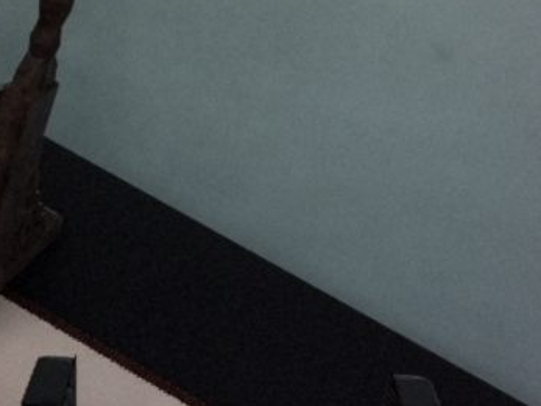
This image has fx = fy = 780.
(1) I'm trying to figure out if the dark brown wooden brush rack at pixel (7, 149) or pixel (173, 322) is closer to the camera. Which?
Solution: The dark brown wooden brush rack at pixel (7, 149).
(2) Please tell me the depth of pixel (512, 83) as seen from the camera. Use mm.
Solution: 452 millimeters.
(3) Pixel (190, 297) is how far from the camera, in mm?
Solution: 451 millimeters.
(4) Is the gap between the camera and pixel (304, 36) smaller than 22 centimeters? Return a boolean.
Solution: False
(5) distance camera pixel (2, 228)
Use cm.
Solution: 34.0 centimeters.
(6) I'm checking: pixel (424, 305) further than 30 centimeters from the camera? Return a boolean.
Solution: True
